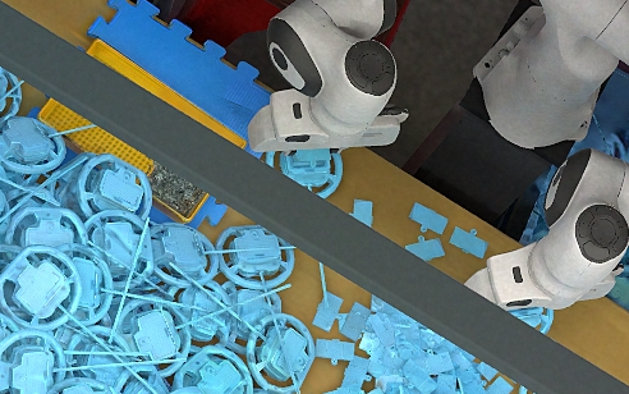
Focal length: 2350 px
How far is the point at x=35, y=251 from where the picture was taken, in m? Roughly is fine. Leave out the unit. 2.9
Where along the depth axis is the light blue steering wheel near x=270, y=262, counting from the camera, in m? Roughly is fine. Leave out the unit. 3.2
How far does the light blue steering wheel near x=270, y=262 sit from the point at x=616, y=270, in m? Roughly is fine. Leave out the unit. 0.5
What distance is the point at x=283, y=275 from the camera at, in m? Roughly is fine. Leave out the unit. 3.1
